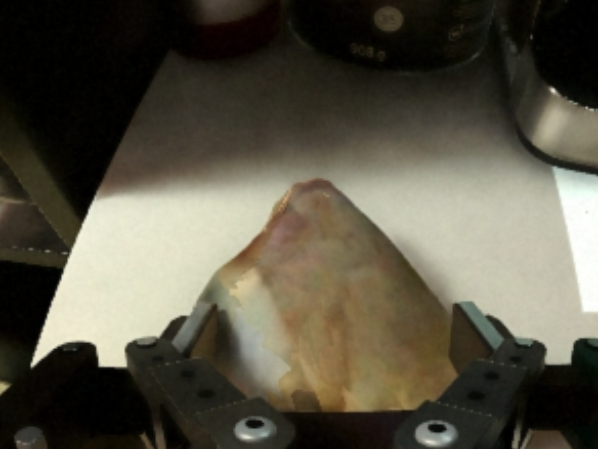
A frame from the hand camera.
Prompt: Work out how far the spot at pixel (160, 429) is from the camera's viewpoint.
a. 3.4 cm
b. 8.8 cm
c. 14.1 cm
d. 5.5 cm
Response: b

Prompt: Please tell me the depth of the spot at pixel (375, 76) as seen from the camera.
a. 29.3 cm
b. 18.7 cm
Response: a

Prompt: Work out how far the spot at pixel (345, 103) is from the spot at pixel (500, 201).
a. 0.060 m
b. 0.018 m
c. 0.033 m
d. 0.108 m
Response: d

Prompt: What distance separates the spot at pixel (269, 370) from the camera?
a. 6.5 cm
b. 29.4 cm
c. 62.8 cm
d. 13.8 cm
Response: d

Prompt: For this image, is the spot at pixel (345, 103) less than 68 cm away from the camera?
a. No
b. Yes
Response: b

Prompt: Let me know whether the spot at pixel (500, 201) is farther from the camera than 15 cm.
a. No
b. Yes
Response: b

